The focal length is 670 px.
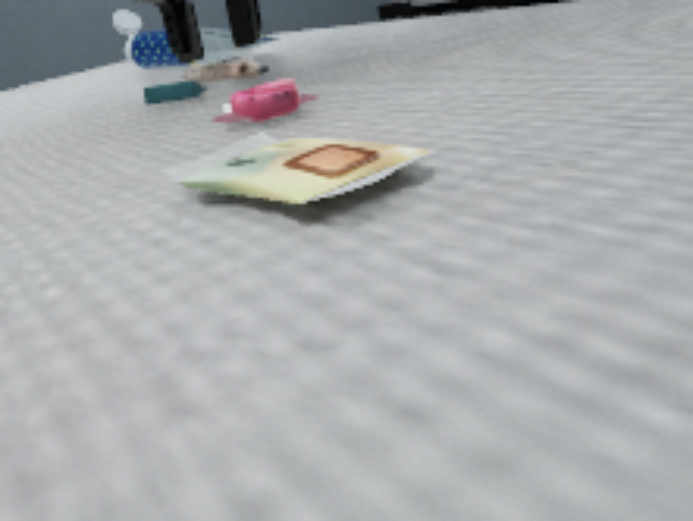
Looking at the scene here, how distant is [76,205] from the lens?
0.203 m

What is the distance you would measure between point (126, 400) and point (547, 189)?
0.102 meters

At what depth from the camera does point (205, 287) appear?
132 mm

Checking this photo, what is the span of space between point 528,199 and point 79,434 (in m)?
0.104

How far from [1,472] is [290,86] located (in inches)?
8.78

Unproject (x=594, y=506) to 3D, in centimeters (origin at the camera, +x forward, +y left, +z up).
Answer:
(7.5, -2.2, -2.3)

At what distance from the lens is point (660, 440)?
83 millimetres

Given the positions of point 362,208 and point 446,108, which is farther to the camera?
point 446,108

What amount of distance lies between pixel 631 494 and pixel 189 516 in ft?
0.145

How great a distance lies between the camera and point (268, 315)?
0.388 ft

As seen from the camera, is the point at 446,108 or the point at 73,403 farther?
the point at 446,108

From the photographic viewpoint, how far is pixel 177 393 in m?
0.098

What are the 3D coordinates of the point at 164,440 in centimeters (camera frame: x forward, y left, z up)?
(8.8, 2.5, -2.4)

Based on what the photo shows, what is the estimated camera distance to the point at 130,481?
0.081 m

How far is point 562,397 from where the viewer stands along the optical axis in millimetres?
91

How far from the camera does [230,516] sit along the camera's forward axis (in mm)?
76
